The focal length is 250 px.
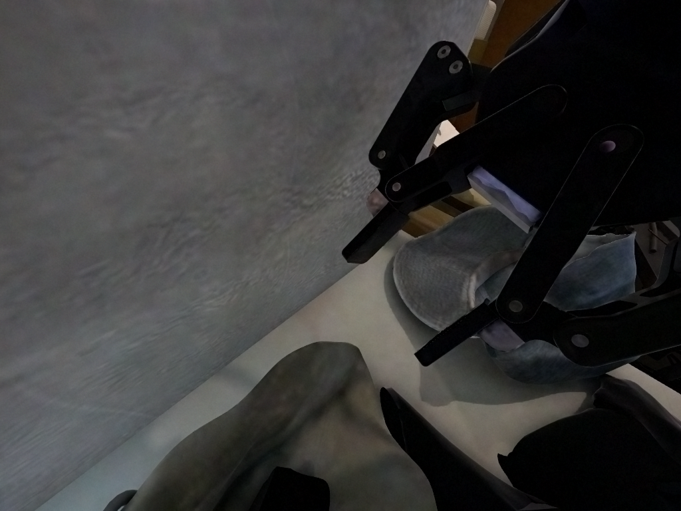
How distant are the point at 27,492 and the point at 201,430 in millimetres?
115

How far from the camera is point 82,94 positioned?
0.222 ft

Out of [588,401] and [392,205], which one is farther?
[588,401]

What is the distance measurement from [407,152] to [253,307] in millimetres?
145

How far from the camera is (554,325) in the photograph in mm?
88

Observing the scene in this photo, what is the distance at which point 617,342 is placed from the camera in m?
0.08

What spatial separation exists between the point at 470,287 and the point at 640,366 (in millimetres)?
559

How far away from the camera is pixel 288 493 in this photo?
11.9 cm

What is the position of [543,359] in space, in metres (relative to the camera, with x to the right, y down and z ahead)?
(0.166, 0.085, 0.209)

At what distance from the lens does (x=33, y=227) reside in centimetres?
7.5

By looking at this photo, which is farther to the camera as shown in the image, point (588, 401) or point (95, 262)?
point (588, 401)

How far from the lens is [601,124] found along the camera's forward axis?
0.08m

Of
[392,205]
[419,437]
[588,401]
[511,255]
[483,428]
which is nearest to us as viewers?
[392,205]

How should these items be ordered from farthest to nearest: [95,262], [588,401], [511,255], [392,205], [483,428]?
[511,255] → [588,401] → [483,428] → [392,205] → [95,262]

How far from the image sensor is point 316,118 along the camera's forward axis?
13.2cm

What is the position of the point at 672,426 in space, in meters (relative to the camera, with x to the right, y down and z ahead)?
(0.233, 0.121, 0.179)

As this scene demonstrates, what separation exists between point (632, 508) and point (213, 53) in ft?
1.00

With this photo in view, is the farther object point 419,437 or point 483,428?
point 483,428

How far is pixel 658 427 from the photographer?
0.18m

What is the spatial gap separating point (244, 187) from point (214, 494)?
13.6cm

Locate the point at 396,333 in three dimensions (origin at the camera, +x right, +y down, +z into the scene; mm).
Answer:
(54, 75, 246)

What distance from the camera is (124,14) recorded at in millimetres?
66
